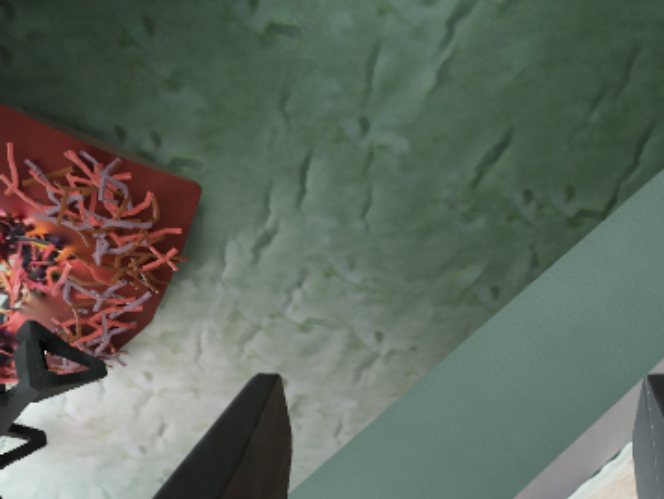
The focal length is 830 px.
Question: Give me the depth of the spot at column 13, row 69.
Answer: 1100 millimetres

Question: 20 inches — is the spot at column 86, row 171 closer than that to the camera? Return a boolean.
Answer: false

